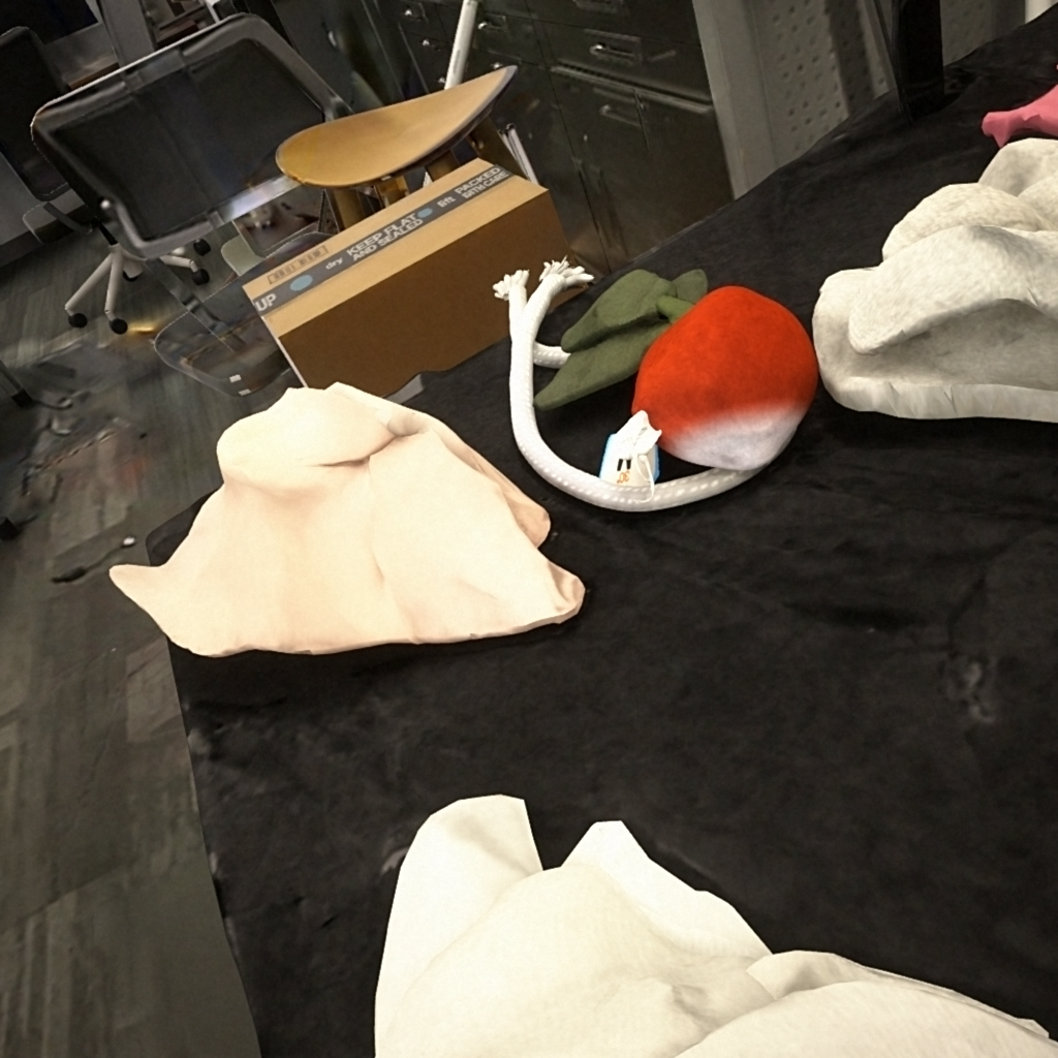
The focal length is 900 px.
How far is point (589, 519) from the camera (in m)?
0.448
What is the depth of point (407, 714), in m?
0.397
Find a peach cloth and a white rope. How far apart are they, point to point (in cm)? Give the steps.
Peach cloth: pixel (369, 545), depth ≈ 40.3 cm
White rope: pixel (577, 480), depth ≈ 45.1 cm
Offset across the image ≈ 10.0 cm
Depth offset = 45.1 - 40.3 = 4.8 cm
Distance = √(offset across the image² + depth offset²) = √(10.0² + 4.8²) = 11.1 cm
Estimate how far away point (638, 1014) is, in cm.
22.4
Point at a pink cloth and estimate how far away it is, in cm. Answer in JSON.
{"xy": [1019, 123], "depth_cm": 48.6}
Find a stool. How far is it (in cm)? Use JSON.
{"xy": [433, 128], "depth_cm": 143.1}
